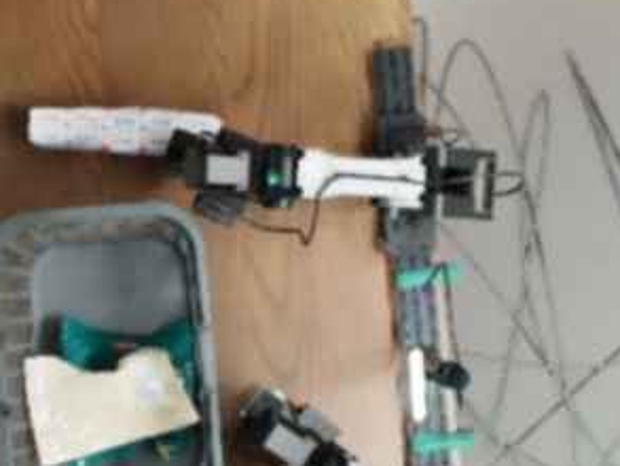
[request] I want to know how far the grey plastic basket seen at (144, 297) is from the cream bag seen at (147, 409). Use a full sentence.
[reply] The estimated distance from the cream bag seen at (147, 409) to the grey plastic basket seen at (144, 297) is 0.19m.
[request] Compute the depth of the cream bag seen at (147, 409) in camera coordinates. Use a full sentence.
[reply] Seen from the camera, the cream bag seen at (147, 409) lies at a depth of 4.41m.
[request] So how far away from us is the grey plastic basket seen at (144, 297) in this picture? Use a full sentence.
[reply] The distance from the camera to the grey plastic basket seen at (144, 297) is 4.52m.
